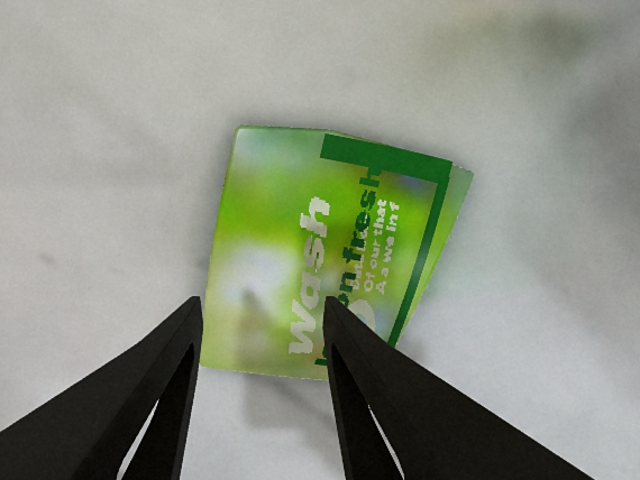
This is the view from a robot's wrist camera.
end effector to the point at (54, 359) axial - 55 millimeters
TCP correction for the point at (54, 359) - 126 millimeters to the left, 88 millimeters down
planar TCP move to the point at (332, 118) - 33 millimeters to the right, 48 millimeters up
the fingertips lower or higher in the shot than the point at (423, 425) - higher
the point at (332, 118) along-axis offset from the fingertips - 78 millimeters
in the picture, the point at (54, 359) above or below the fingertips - below
